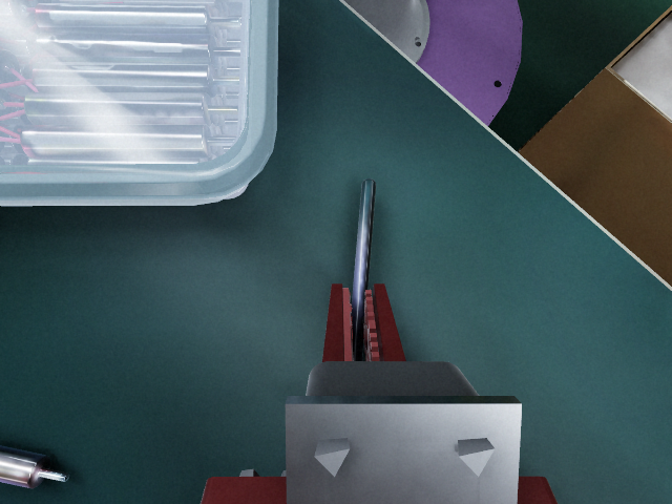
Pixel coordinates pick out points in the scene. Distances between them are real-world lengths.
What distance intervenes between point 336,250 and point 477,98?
0.590 meters

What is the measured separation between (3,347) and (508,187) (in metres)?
0.220

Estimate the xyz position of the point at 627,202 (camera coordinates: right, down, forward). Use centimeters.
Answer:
(40.1, -6.9, 57.7)

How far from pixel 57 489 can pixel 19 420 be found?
3.1 centimetres

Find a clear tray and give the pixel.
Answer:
(89,203)

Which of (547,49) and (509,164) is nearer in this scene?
(509,164)

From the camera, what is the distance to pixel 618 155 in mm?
552

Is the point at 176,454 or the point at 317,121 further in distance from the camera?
the point at 317,121

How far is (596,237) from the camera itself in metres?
0.178

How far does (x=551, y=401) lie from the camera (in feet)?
0.547

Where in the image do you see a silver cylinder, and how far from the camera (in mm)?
[20,463], 153 mm

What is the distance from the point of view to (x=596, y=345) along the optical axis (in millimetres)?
170

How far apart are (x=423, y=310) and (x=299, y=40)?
0.439 feet

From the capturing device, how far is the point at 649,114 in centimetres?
50.5

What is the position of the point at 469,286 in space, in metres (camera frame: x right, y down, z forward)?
(0.056, 0.014, 0.174)

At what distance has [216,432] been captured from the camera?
165 mm

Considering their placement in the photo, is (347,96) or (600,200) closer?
(347,96)

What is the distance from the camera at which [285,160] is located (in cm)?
18.3

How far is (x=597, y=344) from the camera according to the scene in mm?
171
